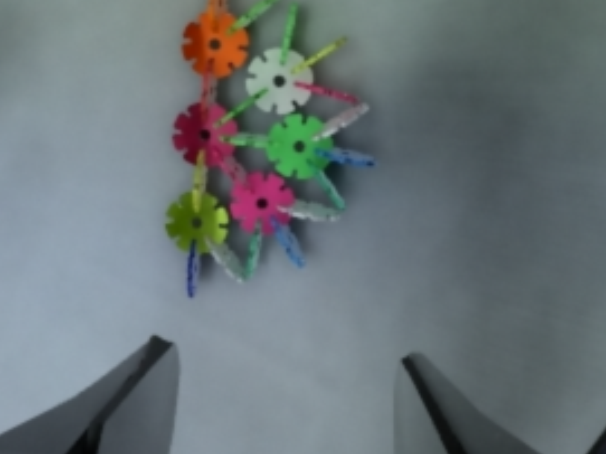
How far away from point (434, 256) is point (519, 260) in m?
0.05

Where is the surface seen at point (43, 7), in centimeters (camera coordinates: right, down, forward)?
(-13.1, -11.6, 34.6)

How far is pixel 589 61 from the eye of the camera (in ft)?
1.17

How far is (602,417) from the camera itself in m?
0.41

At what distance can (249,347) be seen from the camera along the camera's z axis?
1.316 ft

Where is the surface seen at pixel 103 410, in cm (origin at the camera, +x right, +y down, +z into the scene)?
(-2.9, 2.6, 9.9)

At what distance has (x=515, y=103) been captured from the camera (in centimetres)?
36.2

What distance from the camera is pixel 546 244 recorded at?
38.4 cm

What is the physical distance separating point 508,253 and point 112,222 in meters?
0.21

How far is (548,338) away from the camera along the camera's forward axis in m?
0.40

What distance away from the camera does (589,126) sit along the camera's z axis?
36.5 cm

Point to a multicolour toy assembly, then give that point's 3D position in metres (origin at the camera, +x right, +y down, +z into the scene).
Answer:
[202,148], at (-0.049, -0.039, 0.351)

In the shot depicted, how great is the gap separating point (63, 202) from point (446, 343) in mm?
226

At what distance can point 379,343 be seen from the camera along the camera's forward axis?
1.313 feet

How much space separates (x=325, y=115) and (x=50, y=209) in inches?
6.11
